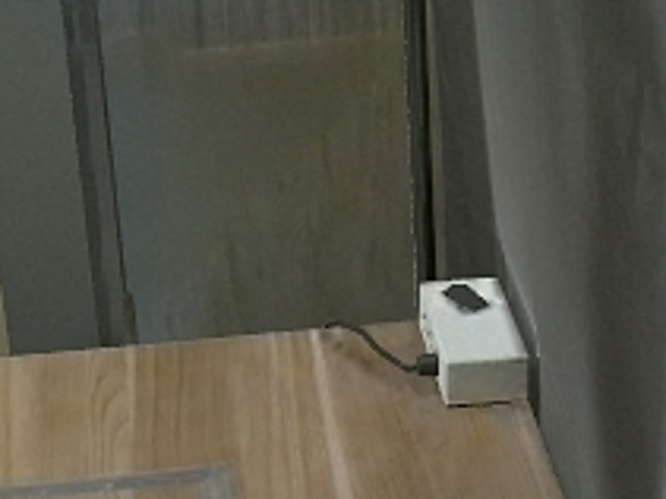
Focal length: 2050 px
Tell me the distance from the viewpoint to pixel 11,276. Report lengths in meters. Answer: 3.11 m
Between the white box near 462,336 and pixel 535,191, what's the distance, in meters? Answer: 0.20 m
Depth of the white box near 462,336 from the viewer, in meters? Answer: 1.79 m
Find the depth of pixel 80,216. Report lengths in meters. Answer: 3.07 m
